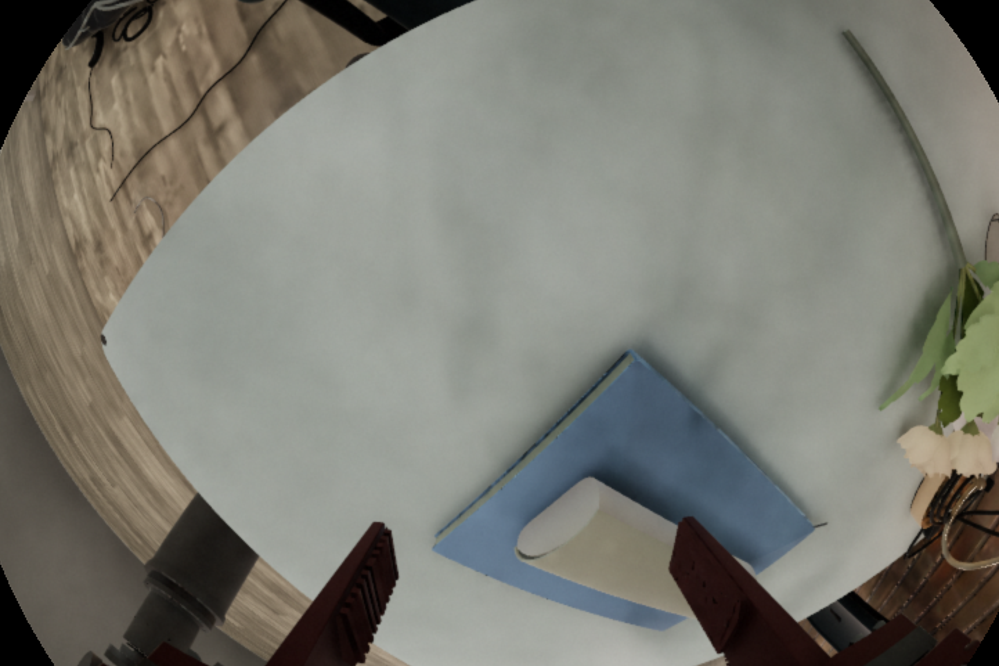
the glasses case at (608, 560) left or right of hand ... right
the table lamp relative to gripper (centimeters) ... 38.8 right, 9.1 down, 7.8 forward
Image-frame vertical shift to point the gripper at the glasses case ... down
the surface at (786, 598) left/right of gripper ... right
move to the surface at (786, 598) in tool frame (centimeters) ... 26.5 right, 19.0 down, 12.0 forward
